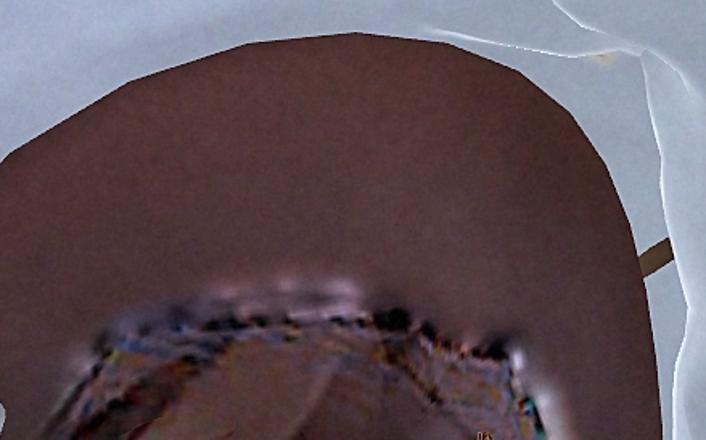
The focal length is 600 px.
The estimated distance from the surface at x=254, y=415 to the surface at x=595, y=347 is twelve centimetres.
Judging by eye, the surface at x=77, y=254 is seventeen centimetres from the camera.
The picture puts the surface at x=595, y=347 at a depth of twenty centimetres.
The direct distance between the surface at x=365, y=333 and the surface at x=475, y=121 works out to seven centimetres.
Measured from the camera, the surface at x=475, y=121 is eighteen centimetres away.
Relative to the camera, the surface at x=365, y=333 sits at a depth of sixteen centimetres.
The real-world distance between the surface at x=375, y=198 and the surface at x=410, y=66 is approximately four centimetres.
